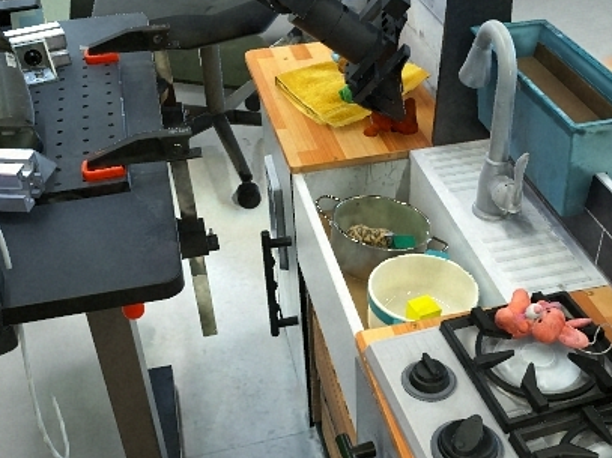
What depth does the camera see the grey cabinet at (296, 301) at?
125.6 centimetres.
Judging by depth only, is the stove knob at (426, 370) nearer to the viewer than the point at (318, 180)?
Yes.
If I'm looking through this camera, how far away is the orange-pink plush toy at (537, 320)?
71.4 centimetres.
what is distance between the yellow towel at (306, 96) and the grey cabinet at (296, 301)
32.0 centimetres.
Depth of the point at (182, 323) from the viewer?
166.8 centimetres.
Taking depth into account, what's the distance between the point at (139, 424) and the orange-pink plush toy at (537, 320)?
59.7 centimetres.
